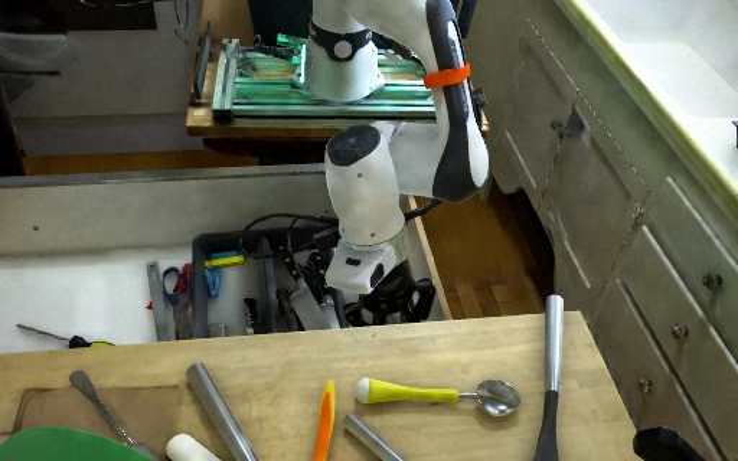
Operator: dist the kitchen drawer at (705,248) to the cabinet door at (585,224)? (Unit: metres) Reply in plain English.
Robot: The direct distance between the kitchen drawer at (705,248) and the cabinet door at (585,224) works out to 0.47 meters.
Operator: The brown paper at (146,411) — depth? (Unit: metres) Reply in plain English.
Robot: From the viewpoint of this photo, the brown paper at (146,411) is 0.72 meters away.
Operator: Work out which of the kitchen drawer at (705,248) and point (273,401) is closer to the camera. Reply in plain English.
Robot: Depth-wise, of the kitchen drawer at (705,248) and point (273,401), the nearer is point (273,401).
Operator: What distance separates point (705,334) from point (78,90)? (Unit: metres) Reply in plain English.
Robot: Point (705,334) and point (78,90) sit about 1.98 meters from each other.
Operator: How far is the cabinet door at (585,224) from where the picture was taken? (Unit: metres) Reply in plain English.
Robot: The camera is separated from the cabinet door at (585,224) by 1.66 meters.
